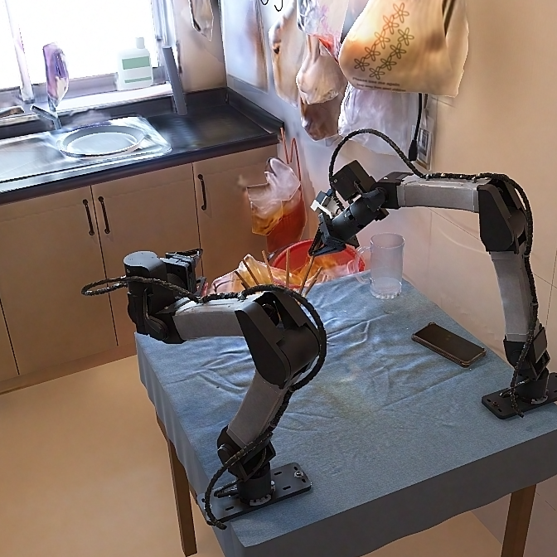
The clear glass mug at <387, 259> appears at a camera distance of 1.87 m.
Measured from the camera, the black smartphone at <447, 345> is 1.71 m away.
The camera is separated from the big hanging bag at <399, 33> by 1.73 m.
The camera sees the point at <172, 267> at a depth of 1.37 m.
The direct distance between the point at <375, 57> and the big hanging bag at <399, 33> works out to 0.08 m.
